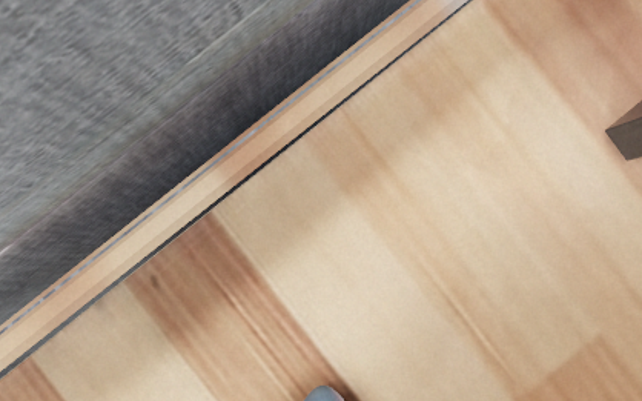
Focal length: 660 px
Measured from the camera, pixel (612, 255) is 176 mm away.
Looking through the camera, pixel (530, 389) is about 173 mm away.
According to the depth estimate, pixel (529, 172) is 178 mm from the camera.
